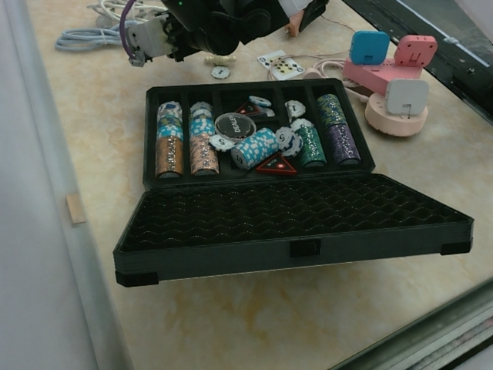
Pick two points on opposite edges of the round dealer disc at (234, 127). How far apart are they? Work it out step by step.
Actual size ≈ 6.2 cm
Opposite edges: (215, 127), (255, 127)
Size in the image = 255 − 215 = 40 px
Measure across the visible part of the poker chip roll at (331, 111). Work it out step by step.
Actual size ≈ 3.7 cm
Opposite edges: (320, 115), (341, 108)
Size in the image = √((341 − 320)² + (115 − 108)²) = 22 px
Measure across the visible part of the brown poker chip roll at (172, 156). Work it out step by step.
Actual size ≈ 3.9 cm
Opposite edges: (155, 157), (183, 156)
Size in the image = √((183 − 155)² + (157 − 156)²) = 28 px
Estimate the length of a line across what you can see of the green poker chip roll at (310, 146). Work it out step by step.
Actual size ≈ 3.2 cm
Opposite edges: (300, 149), (321, 144)
Size in the image = √((321 − 300)² + (149 − 144)²) = 22 px
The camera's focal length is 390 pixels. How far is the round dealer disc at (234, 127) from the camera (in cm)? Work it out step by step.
Depth = focal length × actual size / size in the image = 390 × 6.2 / 40 = 60.5 cm
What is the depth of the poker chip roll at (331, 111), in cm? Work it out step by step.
Depth = focal length × actual size / size in the image = 390 × 3.7 / 22 = 65.6 cm
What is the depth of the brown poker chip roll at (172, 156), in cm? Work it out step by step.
Depth = focal length × actual size / size in the image = 390 × 3.9 / 28 = 54.3 cm
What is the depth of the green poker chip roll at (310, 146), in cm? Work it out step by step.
Depth = focal length × actual size / size in the image = 390 × 3.2 / 22 = 56.7 cm
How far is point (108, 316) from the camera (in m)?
0.483
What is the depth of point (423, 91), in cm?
65.0
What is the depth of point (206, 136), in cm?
57.9
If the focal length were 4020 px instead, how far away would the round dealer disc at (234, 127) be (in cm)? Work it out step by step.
Depth = focal length × actual size / size in the image = 4020 × 6.2 / 40 = 623.1 cm
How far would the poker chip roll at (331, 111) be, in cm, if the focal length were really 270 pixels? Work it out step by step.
Depth = focal length × actual size / size in the image = 270 × 3.7 / 22 = 45.4 cm
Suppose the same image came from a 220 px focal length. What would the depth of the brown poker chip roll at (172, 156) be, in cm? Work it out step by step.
Depth = focal length × actual size / size in the image = 220 × 3.9 / 28 = 30.6 cm
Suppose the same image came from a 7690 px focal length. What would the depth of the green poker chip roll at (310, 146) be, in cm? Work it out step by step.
Depth = focal length × actual size / size in the image = 7690 × 3.2 / 22 = 1118.5 cm
